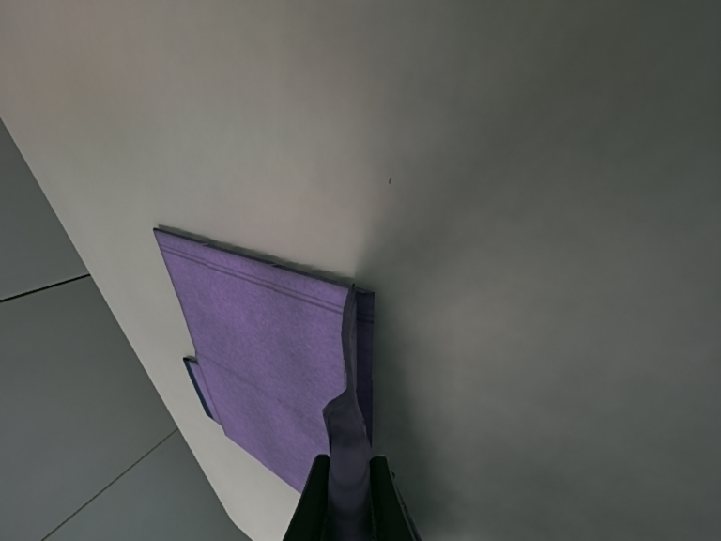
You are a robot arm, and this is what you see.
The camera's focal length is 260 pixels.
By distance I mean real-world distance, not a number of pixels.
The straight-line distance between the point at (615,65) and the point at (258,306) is 20.4 cm.
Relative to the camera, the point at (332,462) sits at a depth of 7.3 cm.
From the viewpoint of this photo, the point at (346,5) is 9.3 cm away.
